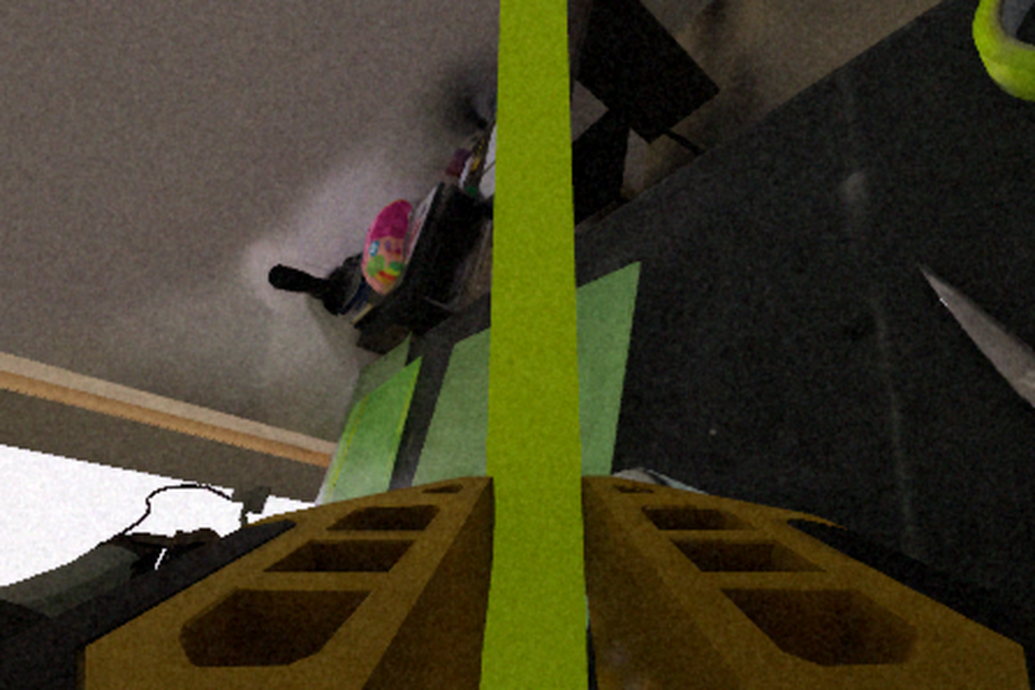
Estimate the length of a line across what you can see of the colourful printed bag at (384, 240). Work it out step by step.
Physical span ≈ 18.3 cm
Edges: (377, 293), (391, 201)
Span in the image = √((391 − 377)² + (293 − 201)²) = 93 px
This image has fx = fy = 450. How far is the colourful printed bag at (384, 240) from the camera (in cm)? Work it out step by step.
Distance = focal length × physical span / span in the image = 450 × 18.3 / 93 = 88.5 cm
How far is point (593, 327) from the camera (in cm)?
36.7
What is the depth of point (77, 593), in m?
0.532
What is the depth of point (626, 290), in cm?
35.0
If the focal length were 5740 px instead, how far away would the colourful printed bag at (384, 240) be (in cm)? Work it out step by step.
Distance = focal length × physical span / span in the image = 5740 × 18.3 / 93 = 1129.5 cm
